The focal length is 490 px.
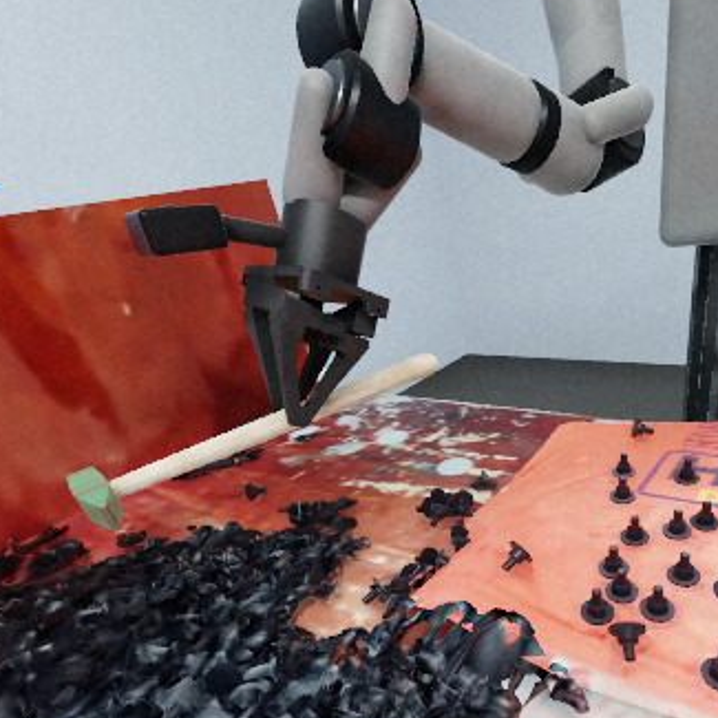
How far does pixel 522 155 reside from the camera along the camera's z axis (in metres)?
0.462

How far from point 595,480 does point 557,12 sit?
49.9 centimetres

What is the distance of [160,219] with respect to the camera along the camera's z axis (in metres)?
0.328

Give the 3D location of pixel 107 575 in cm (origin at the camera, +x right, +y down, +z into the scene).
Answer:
(-15.0, 14.1, 32.9)

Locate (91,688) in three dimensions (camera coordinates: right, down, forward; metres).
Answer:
(-0.110, 0.142, 0.211)

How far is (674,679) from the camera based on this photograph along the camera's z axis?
130 millimetres

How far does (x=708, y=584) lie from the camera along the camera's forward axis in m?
0.163

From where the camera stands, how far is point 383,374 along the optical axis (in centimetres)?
42.6

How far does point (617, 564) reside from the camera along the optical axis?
0.603 feet

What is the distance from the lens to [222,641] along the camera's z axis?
225mm

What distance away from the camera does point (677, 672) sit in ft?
0.432

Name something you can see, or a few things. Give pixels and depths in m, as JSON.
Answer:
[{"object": "hammer", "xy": [89, 489], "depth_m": 0.322}]
